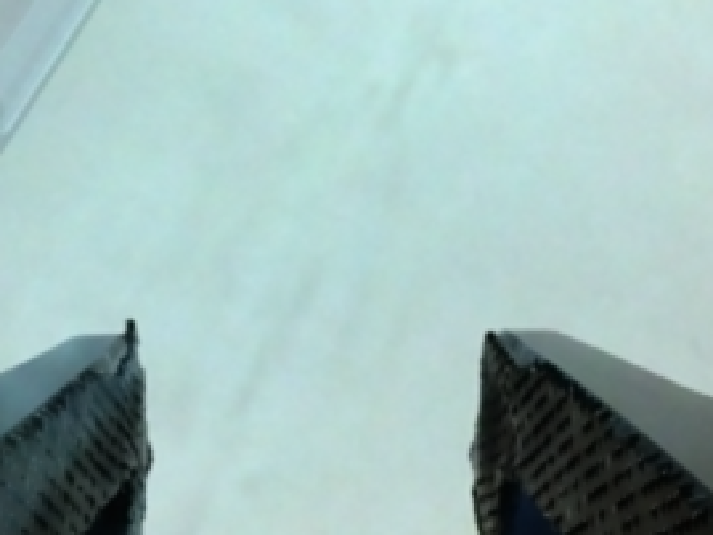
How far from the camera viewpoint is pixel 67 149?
24.38 inches

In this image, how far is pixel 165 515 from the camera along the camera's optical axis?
22.09 inches

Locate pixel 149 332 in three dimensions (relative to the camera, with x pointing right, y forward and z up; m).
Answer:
(-0.079, 0.590, -0.025)

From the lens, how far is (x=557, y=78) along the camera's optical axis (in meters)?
0.660

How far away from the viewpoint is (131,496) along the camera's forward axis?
13.3 cm

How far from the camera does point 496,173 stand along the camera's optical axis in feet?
2.089

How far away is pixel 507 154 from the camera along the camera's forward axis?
641 millimetres

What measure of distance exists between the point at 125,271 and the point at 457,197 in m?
0.138

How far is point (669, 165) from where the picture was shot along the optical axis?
648mm

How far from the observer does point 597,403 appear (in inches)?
4.03

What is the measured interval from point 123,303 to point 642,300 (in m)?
0.206

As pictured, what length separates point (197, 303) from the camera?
597 millimetres

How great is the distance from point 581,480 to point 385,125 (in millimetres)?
541

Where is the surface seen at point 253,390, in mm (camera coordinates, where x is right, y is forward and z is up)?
(-39, 585, -47)

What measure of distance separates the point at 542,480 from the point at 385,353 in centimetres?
48.1

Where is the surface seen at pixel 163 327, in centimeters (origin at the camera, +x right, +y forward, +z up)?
(-7.4, 59.2, -2.3)
